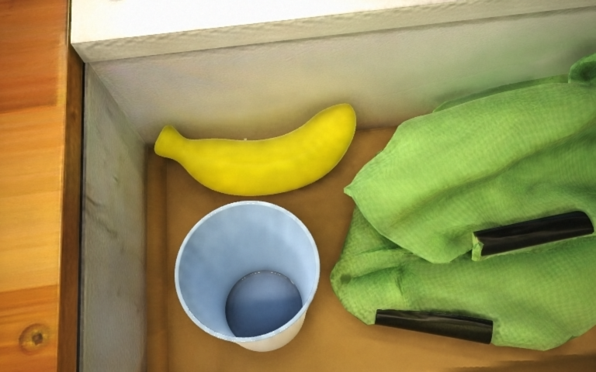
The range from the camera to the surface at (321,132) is 22.9 cm.
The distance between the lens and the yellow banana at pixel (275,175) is 22.9 cm.
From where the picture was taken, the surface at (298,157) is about 22.7 cm away.
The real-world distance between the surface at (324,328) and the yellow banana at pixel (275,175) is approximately 7.5 cm.
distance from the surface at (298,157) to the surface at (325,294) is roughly 6.5 cm
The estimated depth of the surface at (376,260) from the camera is 22.2 cm.
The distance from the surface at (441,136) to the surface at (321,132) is 5.8 cm.
